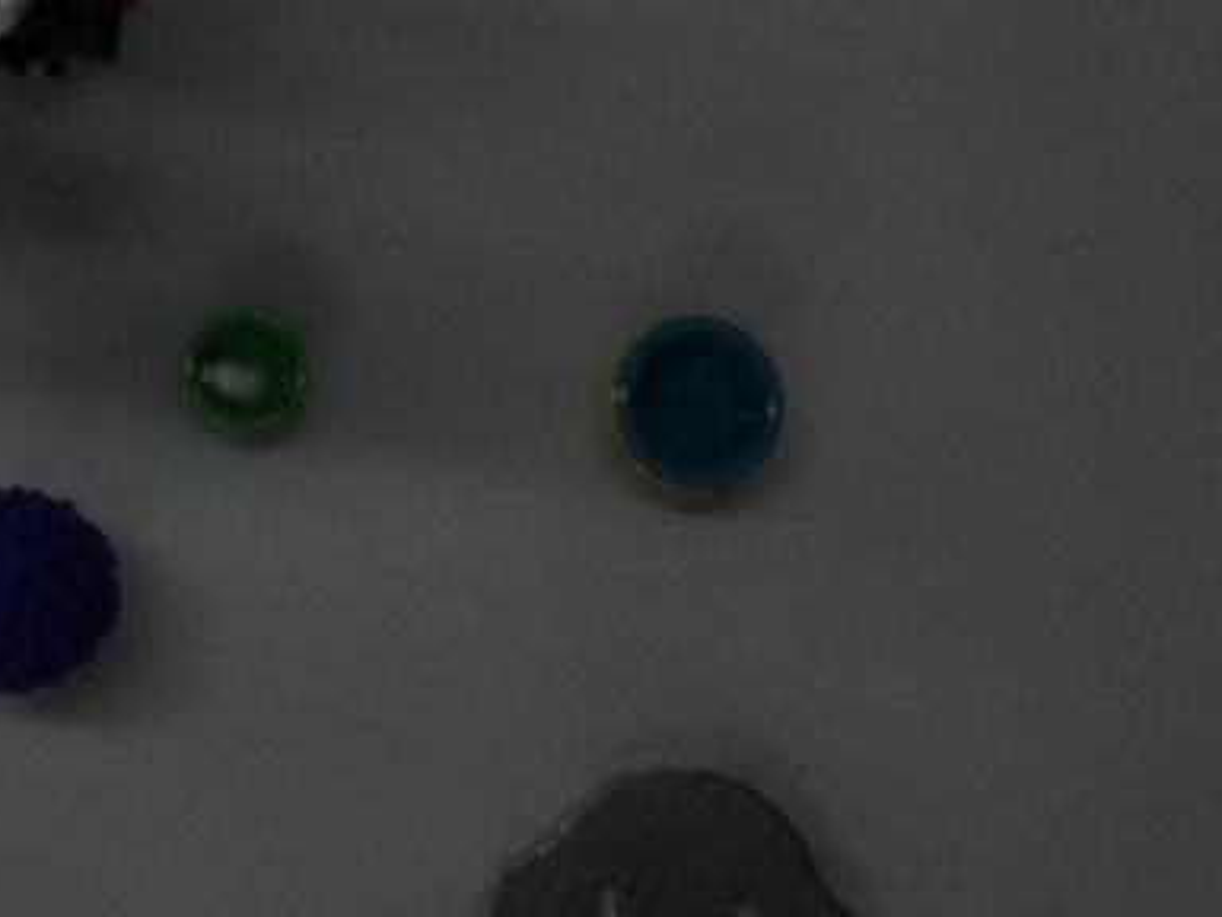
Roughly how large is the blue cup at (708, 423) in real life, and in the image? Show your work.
True size ≈ 8.0 cm
Opposite edges: (659, 324), (737, 480)
Size in the image = √((737 - 659)² + (480 - 324)²) = 174 px
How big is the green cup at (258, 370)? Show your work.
True size ≈ 5.5 cm
Opposite edges: (182, 370), (308, 370)
Size in the image = 308 - 182 = 126 px
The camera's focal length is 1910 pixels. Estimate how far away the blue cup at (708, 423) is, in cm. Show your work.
Depth = focal length · true size / size in the image = 1910 · 8.0 / 174 = 87.8 cm
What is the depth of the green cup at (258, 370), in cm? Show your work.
Depth = focal length · true size / size in the image = 1910 · 5.5 / 126 = 83.4 cm
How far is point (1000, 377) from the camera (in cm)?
98.1
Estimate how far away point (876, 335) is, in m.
0.966
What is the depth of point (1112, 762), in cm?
98.1
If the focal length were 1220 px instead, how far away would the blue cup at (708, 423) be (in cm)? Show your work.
Depth = focal length · true size / size in the image = 1220 · 8.0 / 174 = 56.1 cm
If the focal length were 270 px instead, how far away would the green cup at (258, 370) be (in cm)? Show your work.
Depth = focal length · true size / size in the image = 270 · 5.5 / 126 = 11.8 cm
